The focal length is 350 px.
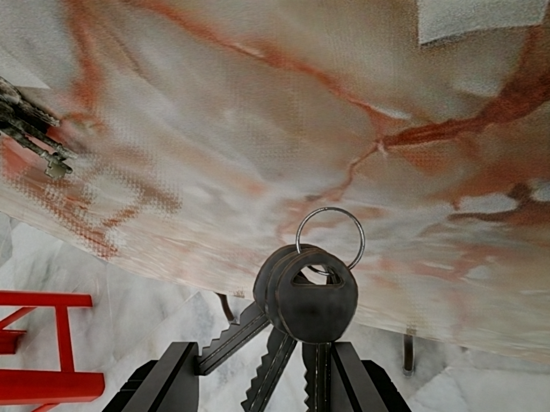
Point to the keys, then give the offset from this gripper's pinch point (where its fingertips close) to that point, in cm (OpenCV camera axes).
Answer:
(312, 313), offset (1.4, -2.1, -0.4)

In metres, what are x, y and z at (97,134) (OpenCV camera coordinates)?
(-0.125, -0.050, 0.244)

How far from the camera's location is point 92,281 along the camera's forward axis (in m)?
1.263

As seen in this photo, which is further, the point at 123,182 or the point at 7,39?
the point at 123,182

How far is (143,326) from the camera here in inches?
44.06

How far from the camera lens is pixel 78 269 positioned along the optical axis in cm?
130.9

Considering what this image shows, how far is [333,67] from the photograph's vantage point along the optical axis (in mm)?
138

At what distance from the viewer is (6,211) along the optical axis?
591mm

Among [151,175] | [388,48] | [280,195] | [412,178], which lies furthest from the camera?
[151,175]

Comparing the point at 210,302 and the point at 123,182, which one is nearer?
the point at 123,182

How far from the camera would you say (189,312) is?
42.64 inches

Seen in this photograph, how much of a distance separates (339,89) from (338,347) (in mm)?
104

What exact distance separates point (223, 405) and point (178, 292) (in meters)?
0.365

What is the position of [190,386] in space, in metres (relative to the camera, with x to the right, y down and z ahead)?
(-0.022, 0.048, 0.091)

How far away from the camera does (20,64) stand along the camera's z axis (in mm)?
192

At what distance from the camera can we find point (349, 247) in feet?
1.029

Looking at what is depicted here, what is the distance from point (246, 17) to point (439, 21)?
6.6 cm

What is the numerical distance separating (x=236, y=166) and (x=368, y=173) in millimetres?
87

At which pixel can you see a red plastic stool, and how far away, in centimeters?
(41, 392), 92.1 centimeters
